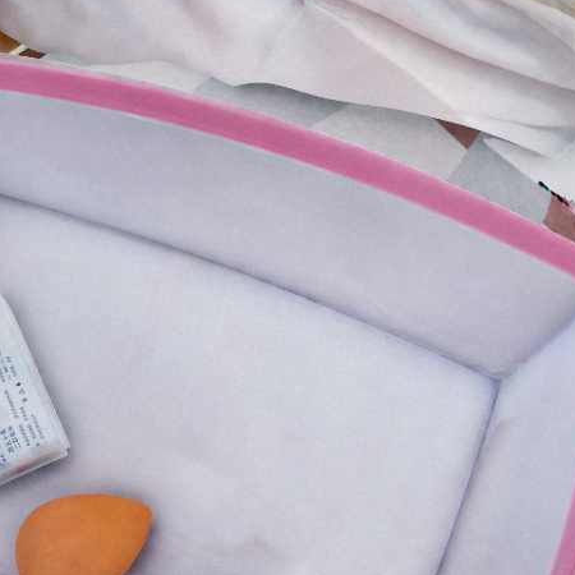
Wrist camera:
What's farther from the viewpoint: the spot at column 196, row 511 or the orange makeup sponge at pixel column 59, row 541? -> spot at column 196, row 511
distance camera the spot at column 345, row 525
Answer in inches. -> 9.3
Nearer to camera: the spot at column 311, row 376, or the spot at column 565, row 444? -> spot at column 565, row 444
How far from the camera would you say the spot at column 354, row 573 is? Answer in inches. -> 8.9
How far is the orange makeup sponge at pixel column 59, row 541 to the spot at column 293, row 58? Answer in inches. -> 10.7
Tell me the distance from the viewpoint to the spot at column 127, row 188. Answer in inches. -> 10.0
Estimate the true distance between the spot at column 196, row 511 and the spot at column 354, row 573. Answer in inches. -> 2.8
